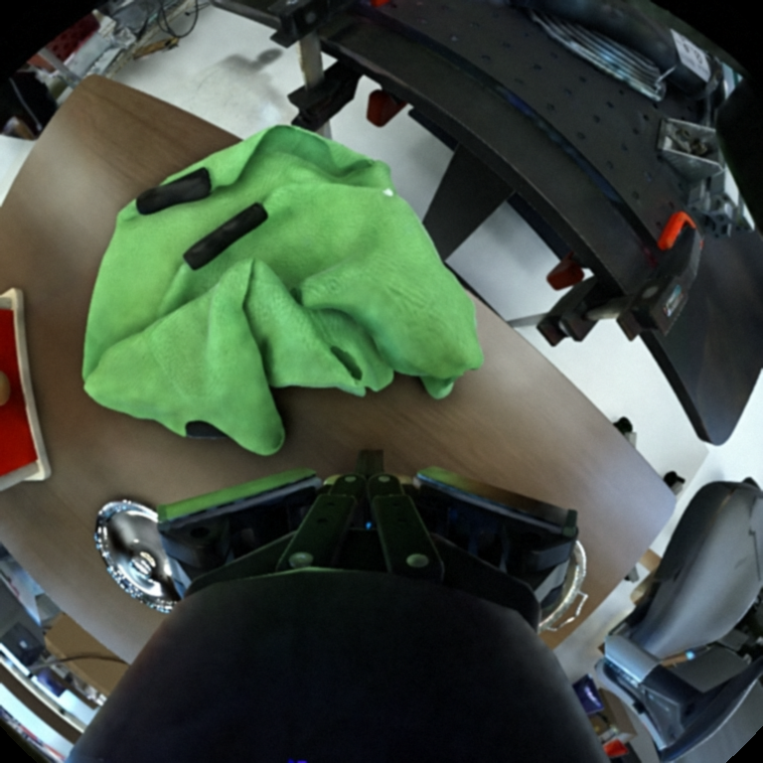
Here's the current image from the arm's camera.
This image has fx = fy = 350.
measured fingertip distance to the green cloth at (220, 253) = 14 cm
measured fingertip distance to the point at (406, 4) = 30 cm
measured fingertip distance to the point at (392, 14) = 28 cm
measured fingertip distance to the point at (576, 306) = 17 cm
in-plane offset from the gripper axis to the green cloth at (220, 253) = left by 8 cm, up by 11 cm
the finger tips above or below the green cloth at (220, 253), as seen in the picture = below
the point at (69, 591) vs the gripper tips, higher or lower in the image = lower
